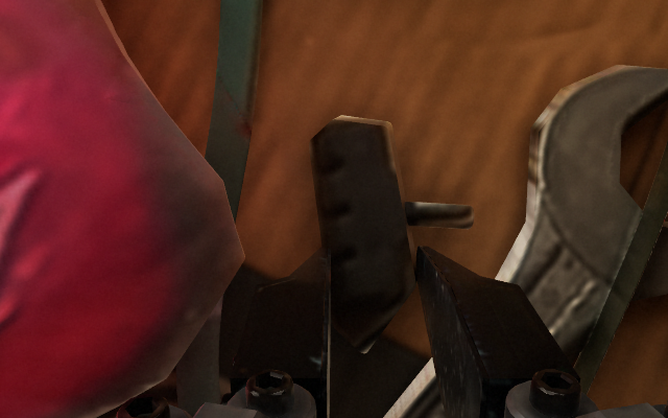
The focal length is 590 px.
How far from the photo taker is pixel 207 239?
11.0 cm

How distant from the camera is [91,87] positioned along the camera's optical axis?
8.9cm

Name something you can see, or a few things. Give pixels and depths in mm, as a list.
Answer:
- small black block [361, 195]: 126 mm

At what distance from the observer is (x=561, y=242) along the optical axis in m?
0.15

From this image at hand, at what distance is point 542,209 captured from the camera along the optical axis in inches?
5.81

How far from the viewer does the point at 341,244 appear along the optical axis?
125mm

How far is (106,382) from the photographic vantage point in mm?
105

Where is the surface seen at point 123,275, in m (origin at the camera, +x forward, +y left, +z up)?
(0.097, 0.035, -0.011)

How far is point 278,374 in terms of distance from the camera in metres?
0.07

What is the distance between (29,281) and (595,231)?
0.415 ft

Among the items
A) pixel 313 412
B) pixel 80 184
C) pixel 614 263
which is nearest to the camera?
pixel 313 412

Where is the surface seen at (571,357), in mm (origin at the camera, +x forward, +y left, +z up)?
(147, -59, -37)

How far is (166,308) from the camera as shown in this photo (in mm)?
108

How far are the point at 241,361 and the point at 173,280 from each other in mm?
36

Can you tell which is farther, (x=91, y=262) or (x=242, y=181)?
(x=242, y=181)

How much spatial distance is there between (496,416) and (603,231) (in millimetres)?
90

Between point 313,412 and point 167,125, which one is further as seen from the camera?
point 167,125
